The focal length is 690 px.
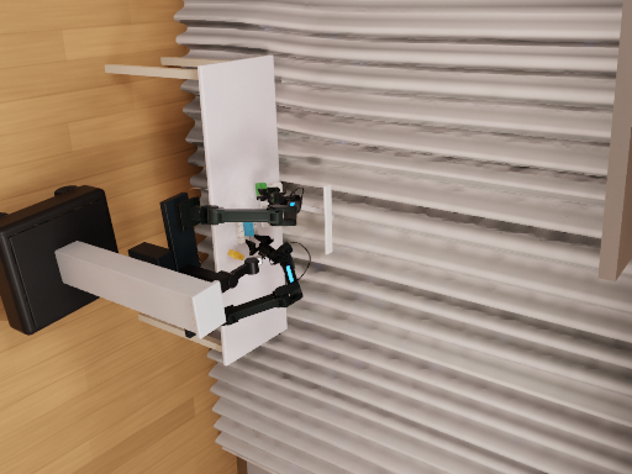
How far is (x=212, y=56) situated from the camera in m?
3.78

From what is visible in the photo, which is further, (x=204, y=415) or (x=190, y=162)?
(x=204, y=415)

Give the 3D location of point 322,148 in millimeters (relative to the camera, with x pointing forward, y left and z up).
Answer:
(3477, -34, 443)

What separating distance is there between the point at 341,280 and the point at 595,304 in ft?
4.23

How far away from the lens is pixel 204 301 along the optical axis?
105.74 inches

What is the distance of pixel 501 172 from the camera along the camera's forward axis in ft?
9.66

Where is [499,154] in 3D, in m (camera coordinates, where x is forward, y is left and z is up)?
(2.875, -0.761, 0.341)

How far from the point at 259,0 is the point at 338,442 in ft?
8.08

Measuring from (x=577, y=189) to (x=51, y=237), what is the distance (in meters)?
2.28

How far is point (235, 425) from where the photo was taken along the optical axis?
463.7cm

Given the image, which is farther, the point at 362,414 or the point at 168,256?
the point at 362,414

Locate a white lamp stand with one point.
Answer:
[328,219]

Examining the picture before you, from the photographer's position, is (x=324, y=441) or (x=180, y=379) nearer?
(x=324, y=441)

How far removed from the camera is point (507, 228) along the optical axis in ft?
9.99

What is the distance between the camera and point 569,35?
2.56m

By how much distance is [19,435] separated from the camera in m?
3.51

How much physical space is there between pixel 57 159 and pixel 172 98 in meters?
0.79

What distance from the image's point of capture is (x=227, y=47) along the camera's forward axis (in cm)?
367.2
